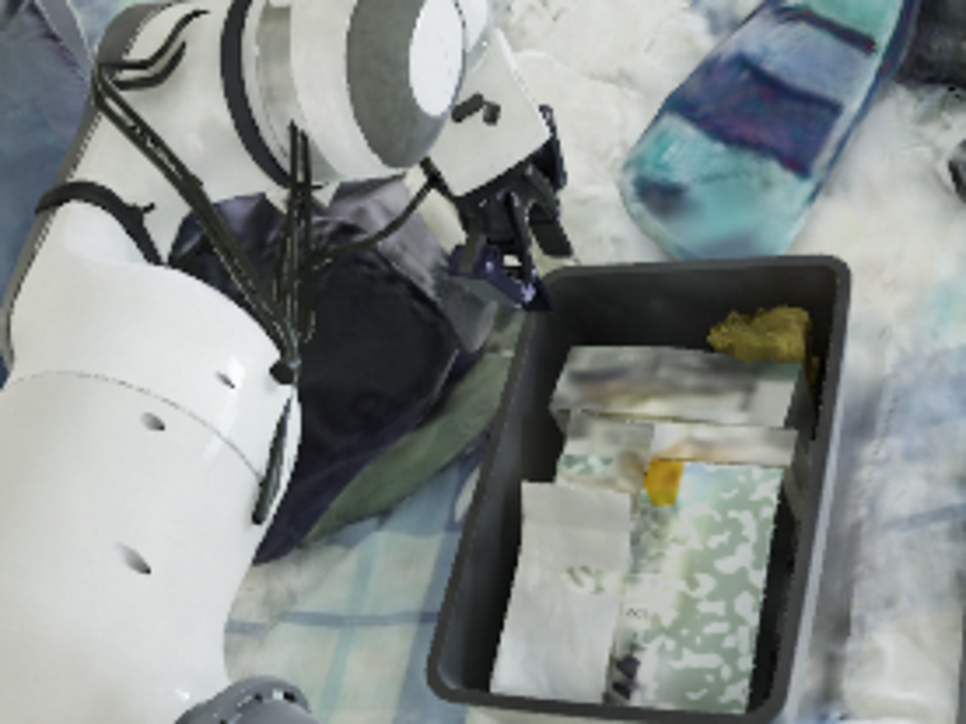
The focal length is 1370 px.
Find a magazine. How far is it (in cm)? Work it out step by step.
Position in the image: (708, 543)
Opposite edges: (567, 568), (762, 596)
Size in the image = √((762 - 567)² + (596 - 568)²) = 197 px
Real size ≈ 14.0 cm
Distance = focal length × real size / size in the image = 1370 × 14.0 / 197 = 97.4 cm
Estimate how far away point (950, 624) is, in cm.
93.7
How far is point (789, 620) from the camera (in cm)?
85.8
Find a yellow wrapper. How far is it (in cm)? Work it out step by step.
Position in the image: (785, 348)
Opposite edges: (731, 314), (818, 362)
Size in the image = √((818 - 731)² + (362 - 314)²) = 99 px
Real size ≈ 7.8 cm
Distance = focal length × real size / size in the image = 1370 × 7.8 / 99 = 107.9 cm
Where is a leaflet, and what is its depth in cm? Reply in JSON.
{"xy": [631, 456], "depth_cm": 97.8}
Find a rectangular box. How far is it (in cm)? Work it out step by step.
Position in the image: (579, 386)
Opposite edges: (556, 387), (811, 405)
Size in the image = √((811 - 556)² + (405 - 387)²) = 256 px
Real size ≈ 19.0 cm
Distance = focal length × real size / size in the image = 1370 × 19.0 / 256 = 101.7 cm
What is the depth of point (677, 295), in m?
1.05
